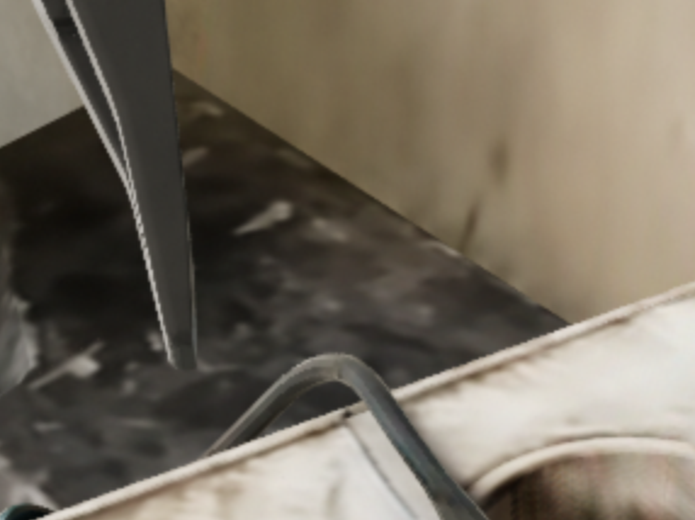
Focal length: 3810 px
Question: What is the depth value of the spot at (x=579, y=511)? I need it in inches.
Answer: Roughly 29.9 inches.

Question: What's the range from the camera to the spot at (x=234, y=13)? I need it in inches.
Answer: Roughly 44.6 inches.

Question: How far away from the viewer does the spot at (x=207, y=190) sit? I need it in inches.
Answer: Roughly 40.4 inches.

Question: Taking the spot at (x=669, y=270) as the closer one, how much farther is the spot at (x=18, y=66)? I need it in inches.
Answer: Roughly 11.8 inches.

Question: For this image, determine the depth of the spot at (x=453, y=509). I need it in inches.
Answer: Roughly 28.2 inches.

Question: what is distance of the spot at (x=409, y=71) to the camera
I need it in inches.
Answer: Roughly 41.5 inches.

